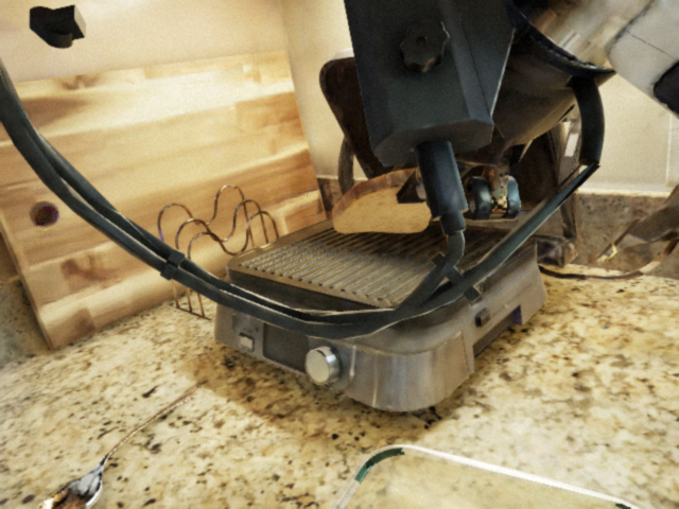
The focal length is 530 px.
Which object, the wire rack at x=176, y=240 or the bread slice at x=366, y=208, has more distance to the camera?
wire rack

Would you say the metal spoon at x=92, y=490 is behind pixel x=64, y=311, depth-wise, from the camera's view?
No.

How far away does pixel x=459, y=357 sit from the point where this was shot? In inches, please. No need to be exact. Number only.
17

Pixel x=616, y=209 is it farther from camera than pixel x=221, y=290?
Yes.

